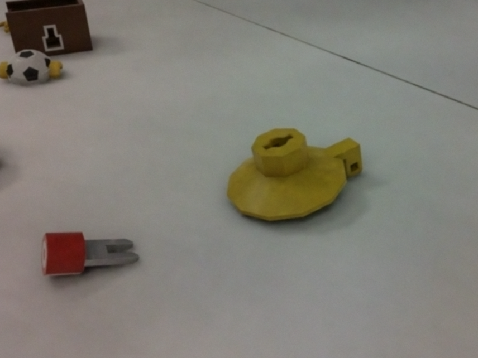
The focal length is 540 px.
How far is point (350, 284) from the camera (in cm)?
26.6
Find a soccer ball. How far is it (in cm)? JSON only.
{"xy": [42, 69], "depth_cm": 51.2}
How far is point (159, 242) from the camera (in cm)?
29.9
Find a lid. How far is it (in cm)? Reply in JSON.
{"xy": [311, 184], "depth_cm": 30.9}
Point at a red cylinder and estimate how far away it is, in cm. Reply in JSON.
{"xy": [66, 255], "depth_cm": 26.4}
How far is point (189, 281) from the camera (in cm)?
27.1
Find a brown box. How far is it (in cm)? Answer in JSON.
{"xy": [67, 17], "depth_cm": 57.2}
